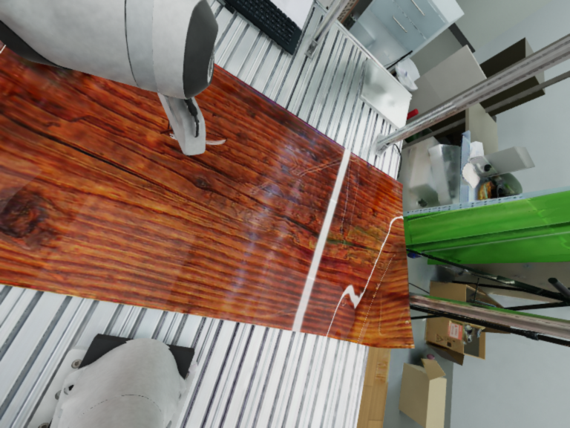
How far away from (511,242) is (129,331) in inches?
68.92

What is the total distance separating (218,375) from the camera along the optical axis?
47.7cm

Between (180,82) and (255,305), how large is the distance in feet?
1.562

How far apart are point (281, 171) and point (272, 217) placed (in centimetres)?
14.0

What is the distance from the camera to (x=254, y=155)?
578mm

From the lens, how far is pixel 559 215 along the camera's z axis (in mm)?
887

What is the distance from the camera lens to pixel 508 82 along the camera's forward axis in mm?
510

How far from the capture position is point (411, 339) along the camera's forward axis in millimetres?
533

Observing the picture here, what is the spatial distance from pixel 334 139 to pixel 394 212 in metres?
0.362

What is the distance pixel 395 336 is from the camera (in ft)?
1.857

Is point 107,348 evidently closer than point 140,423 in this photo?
No

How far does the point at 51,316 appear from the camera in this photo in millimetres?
363

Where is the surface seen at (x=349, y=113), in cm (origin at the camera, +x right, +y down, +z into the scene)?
(23.8, -37.2, 78.0)

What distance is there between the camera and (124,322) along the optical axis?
40.7 centimetres

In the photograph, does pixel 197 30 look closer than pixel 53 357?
Yes

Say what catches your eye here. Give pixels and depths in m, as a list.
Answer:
- black keyboard (265,15): 0.643 m

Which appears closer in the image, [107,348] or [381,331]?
[107,348]

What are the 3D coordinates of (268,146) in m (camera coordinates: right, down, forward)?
(-0.048, -0.194, 0.602)
